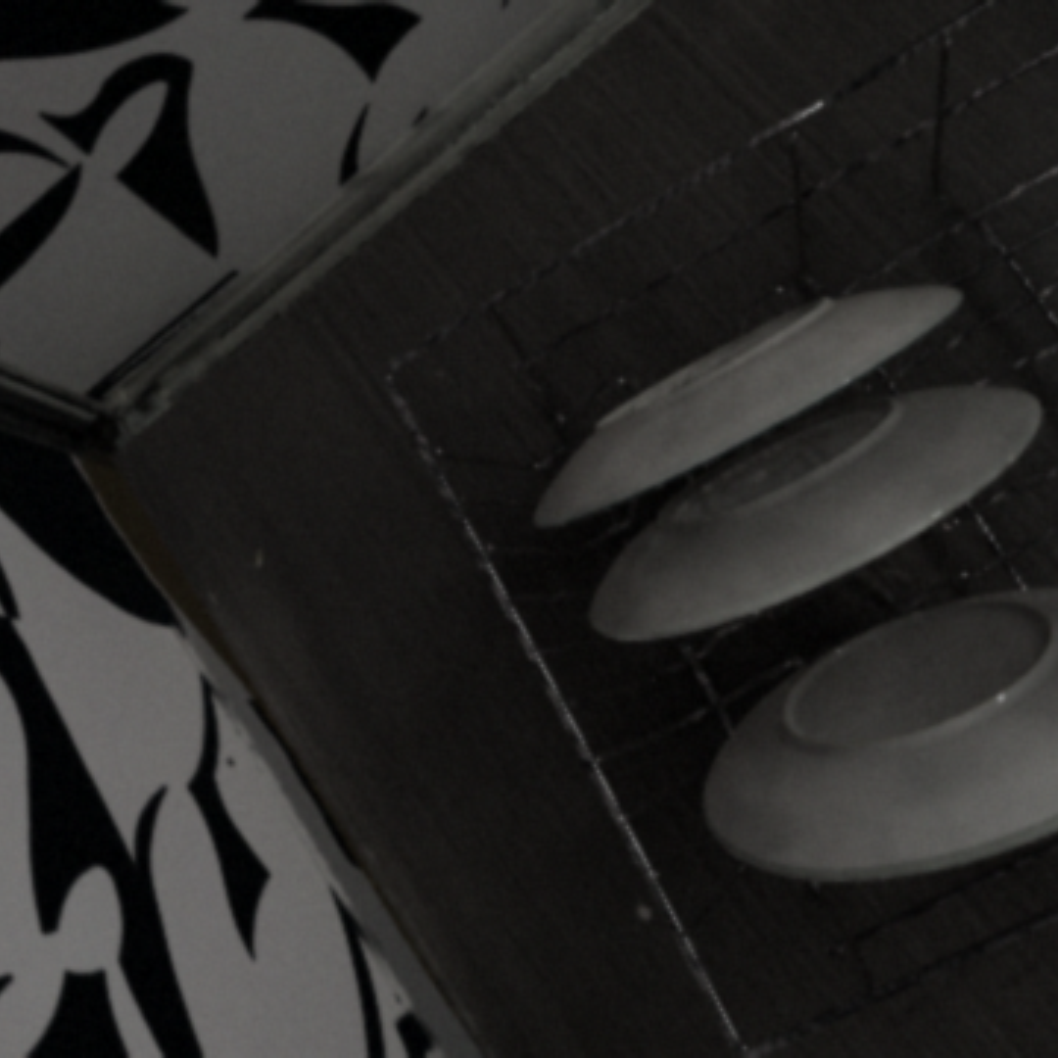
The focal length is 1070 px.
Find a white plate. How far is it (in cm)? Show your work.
Location: (800, 342)
Edges: (540, 499), (939, 285)
Size in pixels = sqrt((939 - 540)**2 + (499 - 285)**2) = 453 px
Physical size ~ 17.8 cm
Depth = focal length * physical size / size in pixels = 1070 * 17.8 / 453 = 42.0 cm
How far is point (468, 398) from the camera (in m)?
0.61
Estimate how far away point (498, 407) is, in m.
0.61
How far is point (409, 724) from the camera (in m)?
0.59
